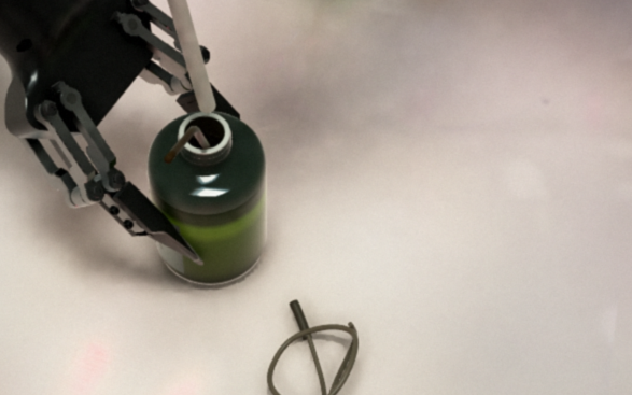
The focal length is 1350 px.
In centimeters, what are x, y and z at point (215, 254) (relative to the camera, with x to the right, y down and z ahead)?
(-5.1, 2.9, 68.4)

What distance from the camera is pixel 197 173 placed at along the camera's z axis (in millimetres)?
651

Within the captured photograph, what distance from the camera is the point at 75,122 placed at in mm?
634

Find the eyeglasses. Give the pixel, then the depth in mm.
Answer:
(353,333), 678 mm

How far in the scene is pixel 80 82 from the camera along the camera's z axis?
2.105 feet

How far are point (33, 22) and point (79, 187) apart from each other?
8.1 cm

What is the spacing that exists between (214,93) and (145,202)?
0.236 feet

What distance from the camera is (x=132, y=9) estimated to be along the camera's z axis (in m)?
0.659

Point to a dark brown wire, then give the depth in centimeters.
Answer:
(178, 147), 53.8 centimeters

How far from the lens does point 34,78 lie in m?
0.629

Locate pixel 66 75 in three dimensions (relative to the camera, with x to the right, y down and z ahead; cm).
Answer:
(-11.8, -5.7, 63.8)

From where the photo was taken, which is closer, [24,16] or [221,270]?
[24,16]

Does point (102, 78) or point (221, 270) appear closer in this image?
point (102, 78)

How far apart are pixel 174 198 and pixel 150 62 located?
0.265 feet

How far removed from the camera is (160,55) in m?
0.667

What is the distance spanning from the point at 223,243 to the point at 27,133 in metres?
0.112

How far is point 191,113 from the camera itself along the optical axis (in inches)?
26.55

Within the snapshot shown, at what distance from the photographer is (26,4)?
61.8cm
